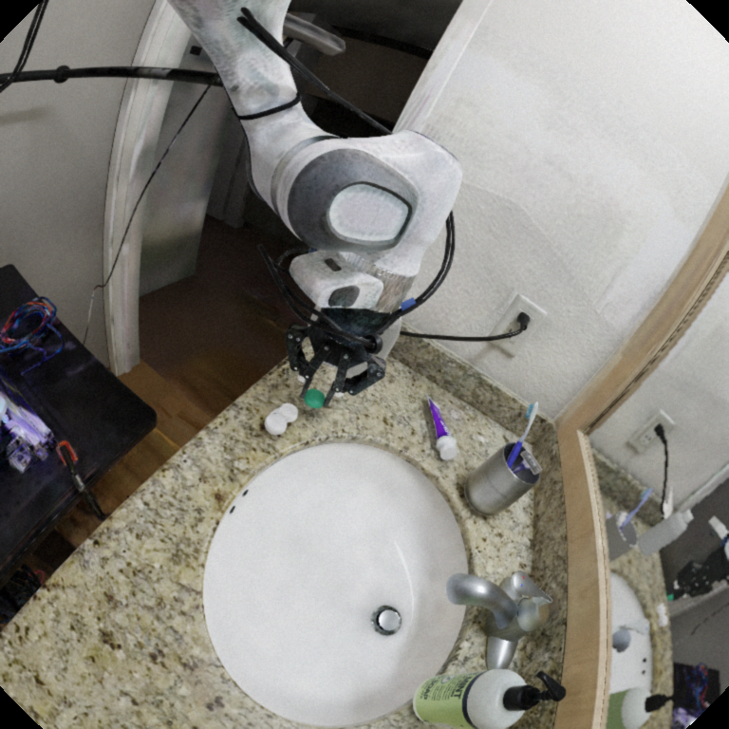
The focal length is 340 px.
Need to know if the tap at (x=501, y=628) is further from the camera than the green bottle at (x=434, y=697).
Yes

Need to know if point (x=62, y=364) is further from the camera than point (x=199, y=359).
No

Need to know if the faucet at (x=523, y=583) is further from the camera than the black power cord at (x=497, y=338).
No

Need to know if point (x=575, y=352) is further from the camera than point (x=687, y=294).
Yes

Need to know if point (x=277, y=367) is further from the camera than point (x=281, y=127).
Yes

For the log: distance between the faucet at (x=523, y=583) and the black power cord at (x=497, y=338) in cm?
38.9 cm

